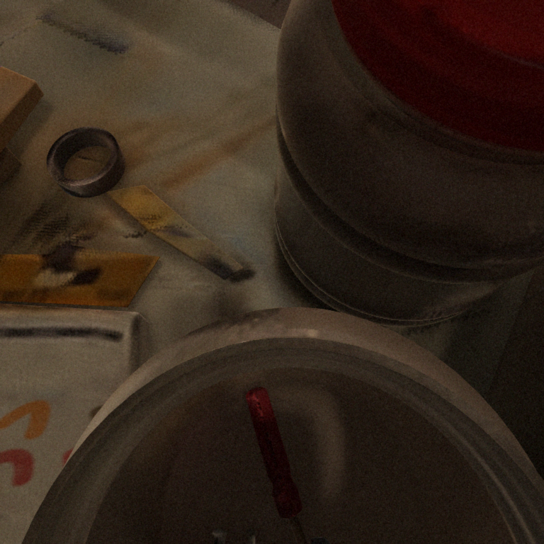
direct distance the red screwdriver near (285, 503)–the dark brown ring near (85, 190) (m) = 0.233
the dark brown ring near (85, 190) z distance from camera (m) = 0.327
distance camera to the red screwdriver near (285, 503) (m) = 0.232
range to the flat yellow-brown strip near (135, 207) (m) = 0.328
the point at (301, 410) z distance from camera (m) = 0.284
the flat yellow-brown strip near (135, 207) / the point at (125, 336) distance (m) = 0.095
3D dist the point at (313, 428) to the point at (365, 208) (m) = 0.161
